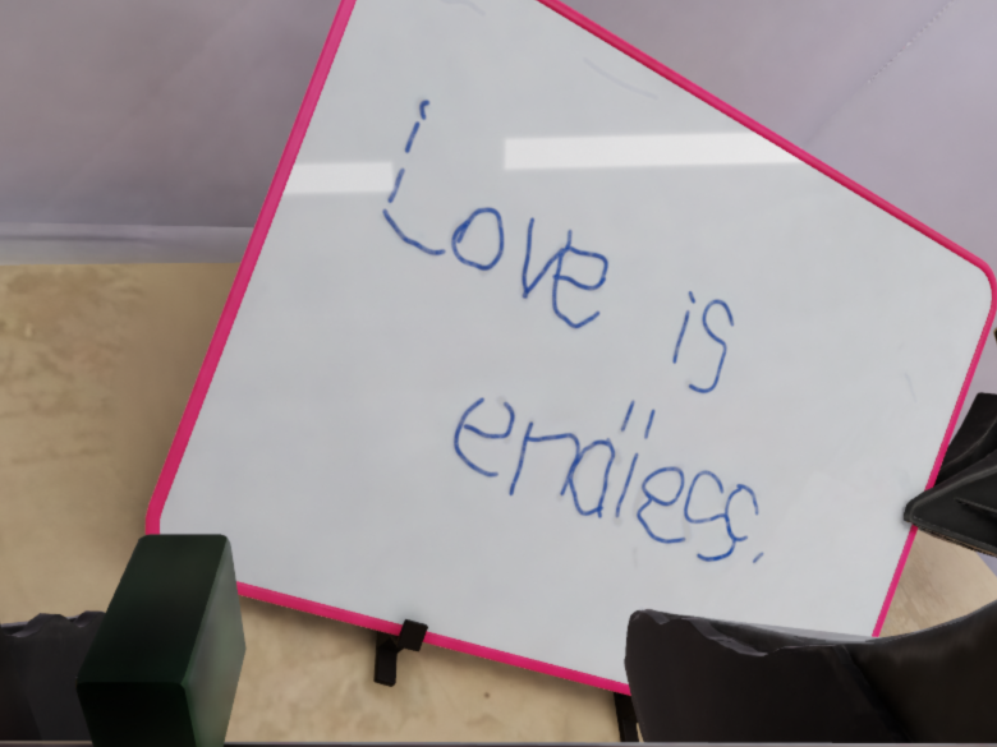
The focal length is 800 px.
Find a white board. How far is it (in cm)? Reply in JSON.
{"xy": [518, 456], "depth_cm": 38.4}
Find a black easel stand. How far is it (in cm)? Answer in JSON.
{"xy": [385, 648], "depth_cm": 38.7}
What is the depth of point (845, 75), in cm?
85.5
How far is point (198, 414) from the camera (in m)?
0.33
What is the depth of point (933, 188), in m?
0.86
